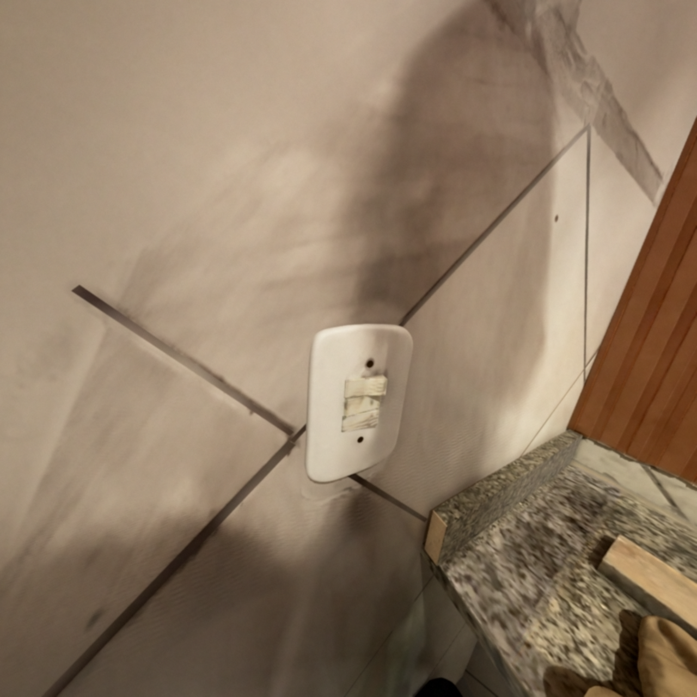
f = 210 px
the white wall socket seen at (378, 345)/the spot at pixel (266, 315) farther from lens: the white wall socket seen at (378, 345)
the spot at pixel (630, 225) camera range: 324mm
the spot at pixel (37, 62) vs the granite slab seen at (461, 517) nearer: the spot at pixel (37, 62)
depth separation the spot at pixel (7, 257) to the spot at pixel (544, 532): 244mm
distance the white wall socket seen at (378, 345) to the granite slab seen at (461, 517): 263mm
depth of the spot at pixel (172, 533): 130mm
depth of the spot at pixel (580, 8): 163mm
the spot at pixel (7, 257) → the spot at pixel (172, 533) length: 155mm
